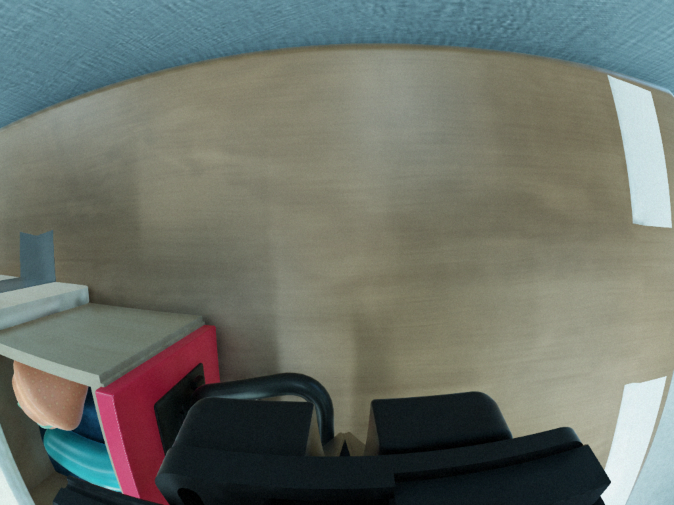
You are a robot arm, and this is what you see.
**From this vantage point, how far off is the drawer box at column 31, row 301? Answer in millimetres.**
123 mm

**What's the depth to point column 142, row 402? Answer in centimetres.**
9.9 cm

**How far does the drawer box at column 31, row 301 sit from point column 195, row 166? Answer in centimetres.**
11.2 cm

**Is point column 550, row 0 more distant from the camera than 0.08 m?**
yes

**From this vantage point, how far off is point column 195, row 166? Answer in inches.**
6.5 in

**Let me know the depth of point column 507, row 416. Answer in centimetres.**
16.4 cm

